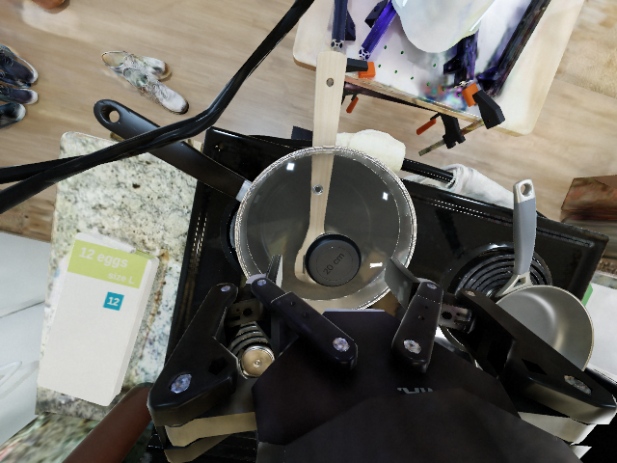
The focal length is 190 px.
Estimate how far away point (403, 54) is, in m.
0.420
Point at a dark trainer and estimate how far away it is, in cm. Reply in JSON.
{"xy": [26, 74], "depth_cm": 103.3}
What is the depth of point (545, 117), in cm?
122.3
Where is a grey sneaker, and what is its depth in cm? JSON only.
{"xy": [168, 98], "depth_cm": 106.0}
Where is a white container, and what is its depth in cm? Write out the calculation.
Location: (101, 268)
Opposite edges: (73, 396), (120, 241)
Span in the image = sqrt((120 - 73)**2 + (396 - 241)**2) = 162 px
Physical span ~ 29.8 cm
Depth = focal length * physical span / span in the image = 190 * 29.8 / 162 = 35.0 cm
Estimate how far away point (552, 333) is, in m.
0.357
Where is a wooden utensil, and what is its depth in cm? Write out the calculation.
Location: (326, 95)
Opposite edges: (314, 98), (341, 99)
Span in the image = sqrt((341 - 314)**2 + (99 - 98)**2) = 27 px
Physical span ~ 2.6 cm
Depth = focal length * physical span / span in the image = 190 * 2.6 / 27 = 18.3 cm
